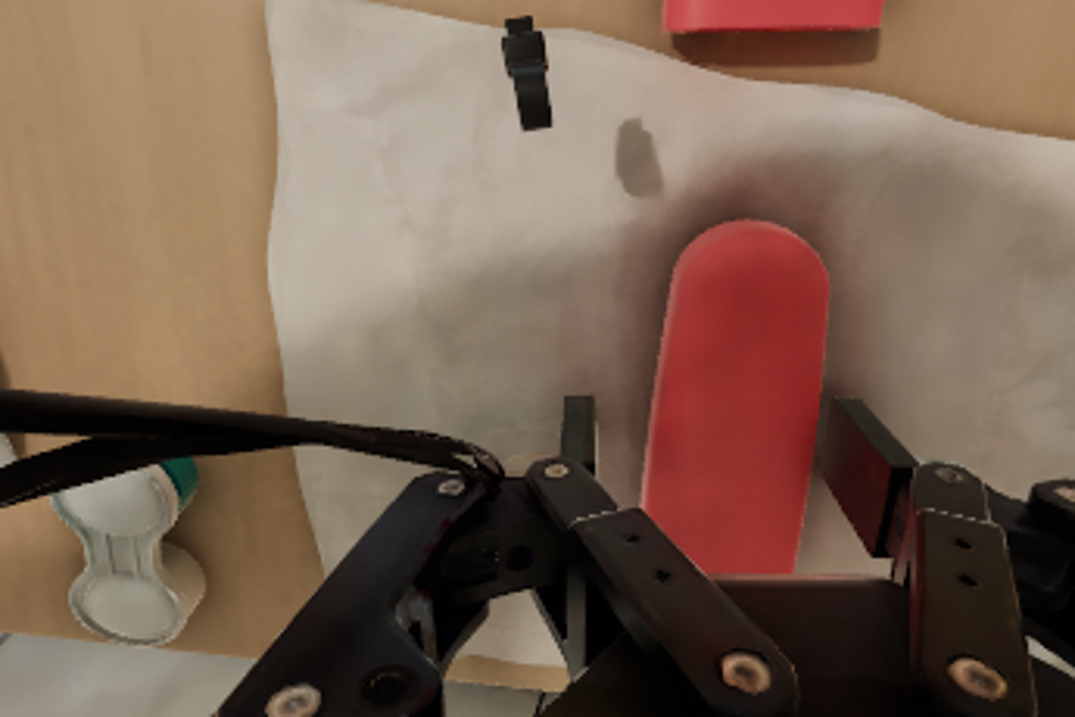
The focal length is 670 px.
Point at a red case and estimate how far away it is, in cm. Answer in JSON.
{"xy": [740, 282], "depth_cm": 13.9}
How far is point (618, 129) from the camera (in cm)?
14.3
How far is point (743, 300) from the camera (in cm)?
14.0
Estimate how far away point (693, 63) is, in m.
0.140
